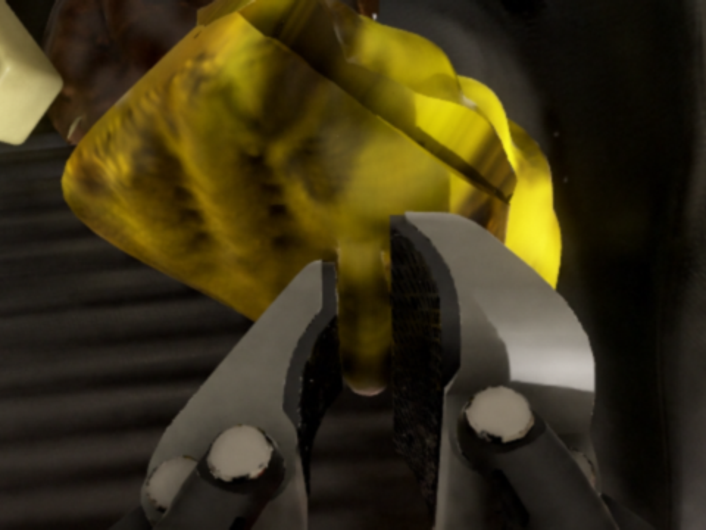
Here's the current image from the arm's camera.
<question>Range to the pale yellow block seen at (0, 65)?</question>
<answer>The pale yellow block seen at (0, 65) sits about 31.1 cm away.</answer>
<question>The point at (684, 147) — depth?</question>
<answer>Close to 25.3 cm.</answer>
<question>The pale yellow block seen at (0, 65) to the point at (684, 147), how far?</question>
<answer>Looks like 29.8 cm.</answer>
